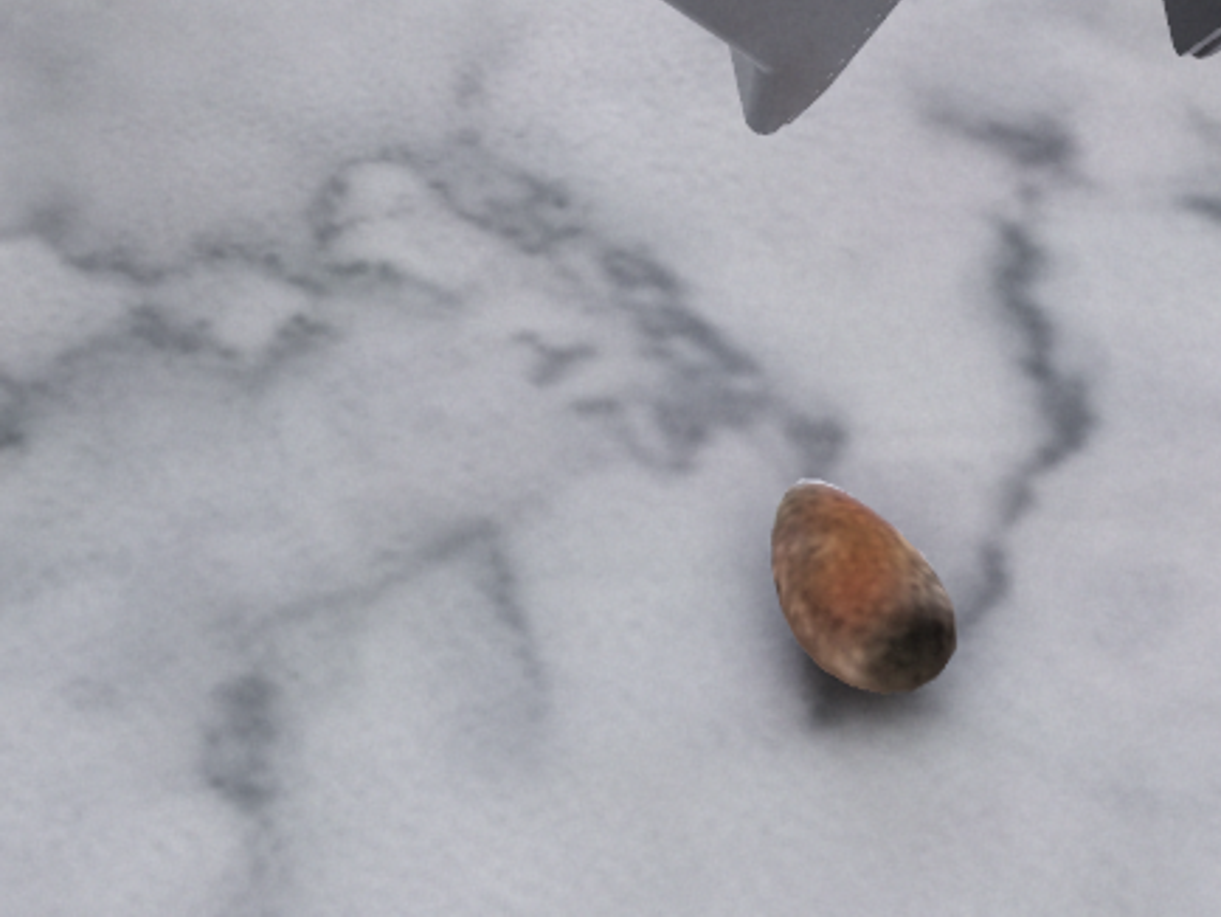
Input: Could you tell me the width of the brown nut at (896, 625), in cm? Digits only.
Output: 1.2
Input: How far does the camera sit from the brown nut at (896, 625), in cm? Digits only.
Output: 37.6
